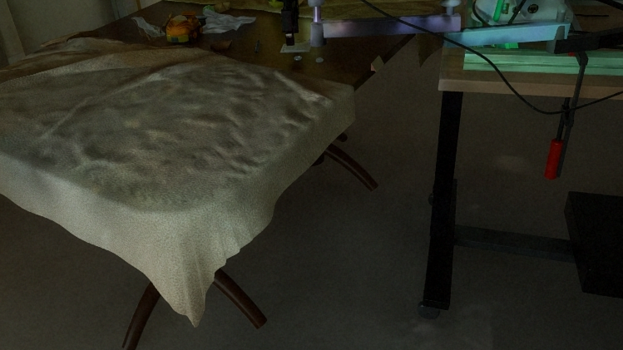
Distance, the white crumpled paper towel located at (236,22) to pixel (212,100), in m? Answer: 0.54
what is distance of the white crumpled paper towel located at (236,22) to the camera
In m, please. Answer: 1.63
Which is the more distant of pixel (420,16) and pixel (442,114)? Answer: pixel (442,114)
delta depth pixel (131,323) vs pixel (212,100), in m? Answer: 0.36
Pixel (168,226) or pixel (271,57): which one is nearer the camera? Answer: pixel (168,226)
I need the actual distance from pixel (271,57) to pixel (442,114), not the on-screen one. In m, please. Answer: 0.51
